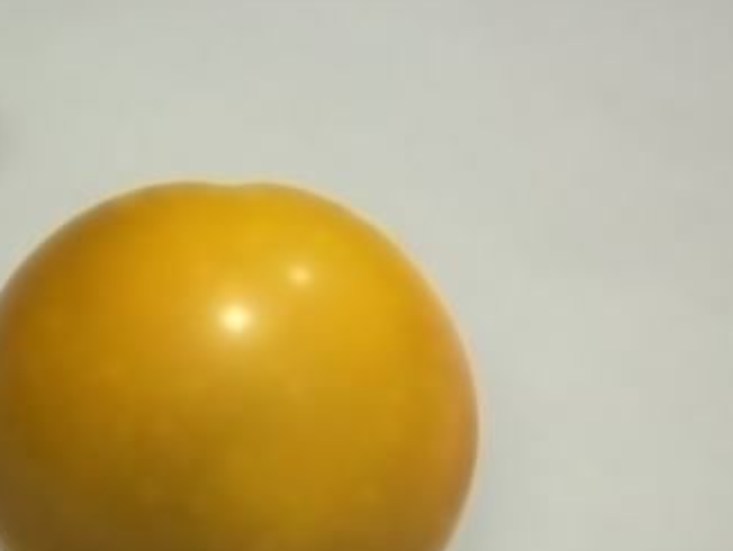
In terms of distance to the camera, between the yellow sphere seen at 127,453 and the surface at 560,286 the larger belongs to the surface at 560,286.
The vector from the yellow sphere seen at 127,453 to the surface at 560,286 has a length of 4.8 inches.
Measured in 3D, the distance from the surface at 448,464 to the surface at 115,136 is 5.5 inches.
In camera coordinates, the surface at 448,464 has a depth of 7.0 inches.
